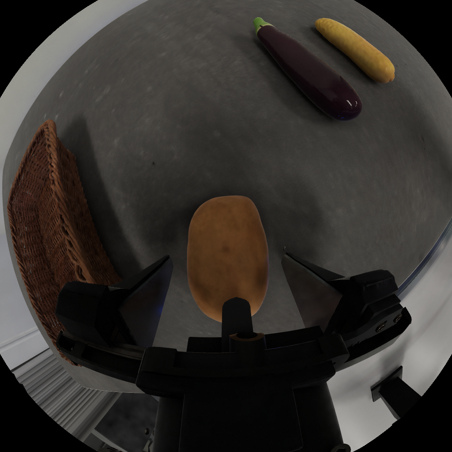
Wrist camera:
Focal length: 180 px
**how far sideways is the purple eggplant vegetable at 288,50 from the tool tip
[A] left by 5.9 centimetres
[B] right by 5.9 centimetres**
[B]

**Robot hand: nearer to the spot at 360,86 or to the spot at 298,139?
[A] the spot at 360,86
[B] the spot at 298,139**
[B]

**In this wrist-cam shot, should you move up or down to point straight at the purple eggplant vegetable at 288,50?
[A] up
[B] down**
[A]

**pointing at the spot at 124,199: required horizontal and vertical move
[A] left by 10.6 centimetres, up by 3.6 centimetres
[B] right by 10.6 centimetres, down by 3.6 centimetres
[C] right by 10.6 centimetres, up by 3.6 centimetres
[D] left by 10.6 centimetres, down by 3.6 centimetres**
[A]

